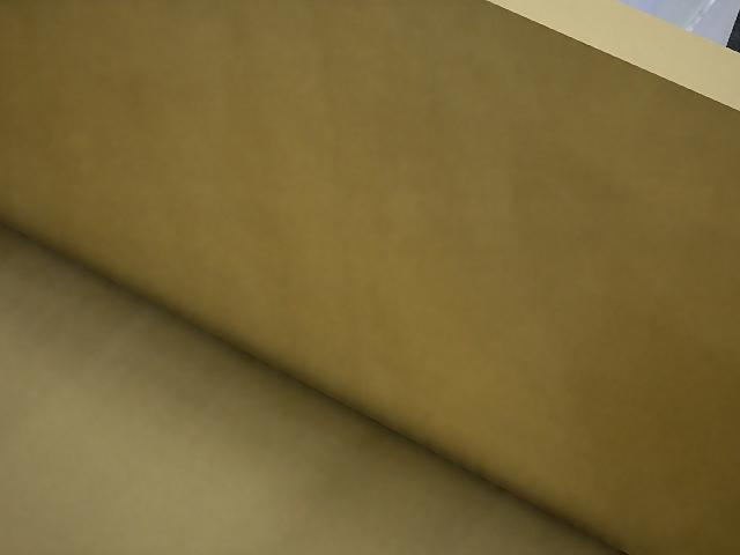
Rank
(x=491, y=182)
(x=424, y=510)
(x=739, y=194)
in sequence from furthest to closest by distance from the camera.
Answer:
(x=424, y=510)
(x=491, y=182)
(x=739, y=194)

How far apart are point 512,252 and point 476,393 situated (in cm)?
3.4

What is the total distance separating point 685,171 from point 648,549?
80 millimetres

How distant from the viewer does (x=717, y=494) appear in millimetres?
251

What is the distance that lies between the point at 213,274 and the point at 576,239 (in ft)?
0.258

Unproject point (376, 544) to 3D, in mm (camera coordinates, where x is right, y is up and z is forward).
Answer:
(1, -46, 265)

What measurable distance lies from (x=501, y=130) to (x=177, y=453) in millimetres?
88

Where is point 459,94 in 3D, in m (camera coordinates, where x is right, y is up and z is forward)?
(0.013, 0.028, 0.230)

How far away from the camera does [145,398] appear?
0.281m

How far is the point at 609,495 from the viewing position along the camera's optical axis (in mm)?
264

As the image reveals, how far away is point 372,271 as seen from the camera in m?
0.262

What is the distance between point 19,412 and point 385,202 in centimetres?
7.9

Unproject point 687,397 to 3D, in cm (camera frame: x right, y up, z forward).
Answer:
(5.0, -1.9, 24.2)

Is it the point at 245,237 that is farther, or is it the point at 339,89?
the point at 245,237

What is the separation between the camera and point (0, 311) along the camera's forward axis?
0.291 meters

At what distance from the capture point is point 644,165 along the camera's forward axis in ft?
0.721

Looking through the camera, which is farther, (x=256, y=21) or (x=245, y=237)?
(x=245, y=237)

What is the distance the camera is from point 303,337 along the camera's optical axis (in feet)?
0.922

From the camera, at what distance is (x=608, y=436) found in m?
0.256

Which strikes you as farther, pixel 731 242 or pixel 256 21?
pixel 256 21

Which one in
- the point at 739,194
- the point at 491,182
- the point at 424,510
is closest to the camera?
the point at 739,194

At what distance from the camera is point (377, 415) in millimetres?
283

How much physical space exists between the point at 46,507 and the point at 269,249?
59mm
